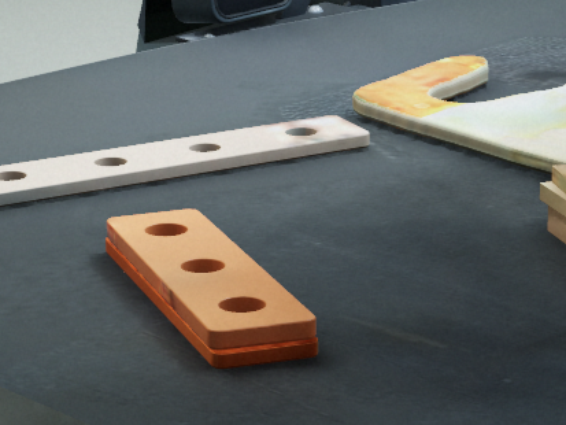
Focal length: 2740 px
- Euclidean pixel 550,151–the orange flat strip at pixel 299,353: 8 inches
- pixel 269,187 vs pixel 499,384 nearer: pixel 499,384
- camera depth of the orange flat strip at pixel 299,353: 29 inches
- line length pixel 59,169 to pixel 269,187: 3 inches
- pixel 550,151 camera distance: 36 inches
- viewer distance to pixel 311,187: 35 inches
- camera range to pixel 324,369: 29 inches
